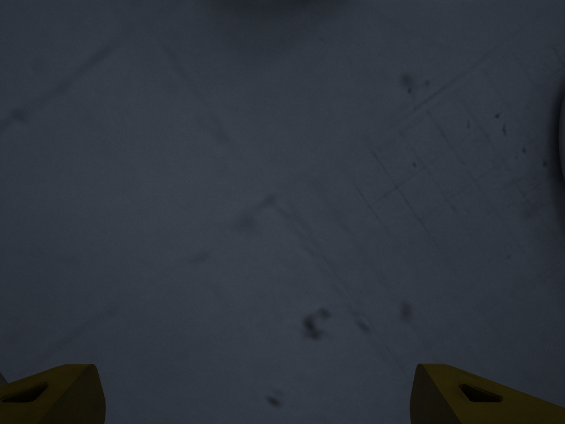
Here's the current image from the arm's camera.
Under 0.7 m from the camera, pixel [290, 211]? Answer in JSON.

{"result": true}

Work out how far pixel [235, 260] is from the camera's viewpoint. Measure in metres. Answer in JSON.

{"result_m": 0.324}

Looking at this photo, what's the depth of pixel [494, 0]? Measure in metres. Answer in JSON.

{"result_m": 0.309}

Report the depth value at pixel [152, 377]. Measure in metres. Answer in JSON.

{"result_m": 0.330}

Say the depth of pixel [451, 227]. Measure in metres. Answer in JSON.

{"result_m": 0.317}

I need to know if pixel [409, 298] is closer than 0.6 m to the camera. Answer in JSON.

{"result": true}

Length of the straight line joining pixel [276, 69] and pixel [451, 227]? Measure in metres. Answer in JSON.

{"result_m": 0.140}

